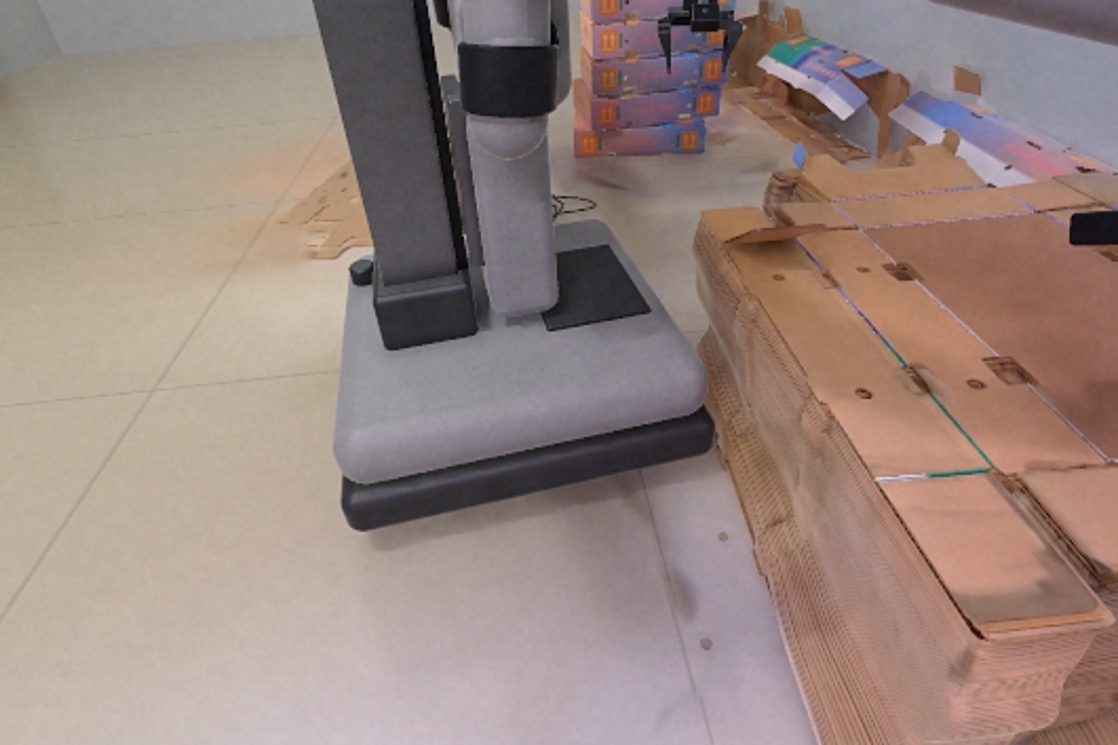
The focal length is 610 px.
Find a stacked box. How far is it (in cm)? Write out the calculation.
Pixel: (657, 108)
Endpoints: (573, 103), (719, 110)
Size in pixels = √((719 - 573)² + (110 - 103)²) = 146 px
True size ≈ 43.8 cm
Distance = focal length × true size / size in pixels = 610 × 43.8 / 146 = 183.0 cm
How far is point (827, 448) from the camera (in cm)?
55.3
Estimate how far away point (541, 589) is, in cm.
72.5
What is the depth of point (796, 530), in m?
0.67
